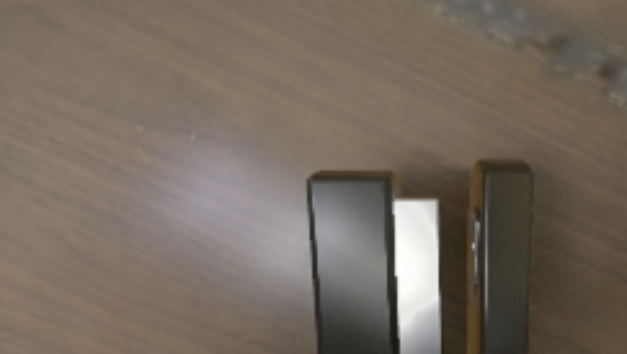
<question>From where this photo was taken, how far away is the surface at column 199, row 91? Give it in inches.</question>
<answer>Around 7.4 in.</answer>
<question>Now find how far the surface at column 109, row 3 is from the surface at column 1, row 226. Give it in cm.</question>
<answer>Somewhere around 10.4 cm.</answer>
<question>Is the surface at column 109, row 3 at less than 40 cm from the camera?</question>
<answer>yes</answer>
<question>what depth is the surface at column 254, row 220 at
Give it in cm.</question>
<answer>18.0 cm or so.</answer>
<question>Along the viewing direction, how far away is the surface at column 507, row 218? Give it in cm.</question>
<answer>The depth is 8.7 cm.</answer>
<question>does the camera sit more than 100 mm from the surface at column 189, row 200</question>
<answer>yes</answer>
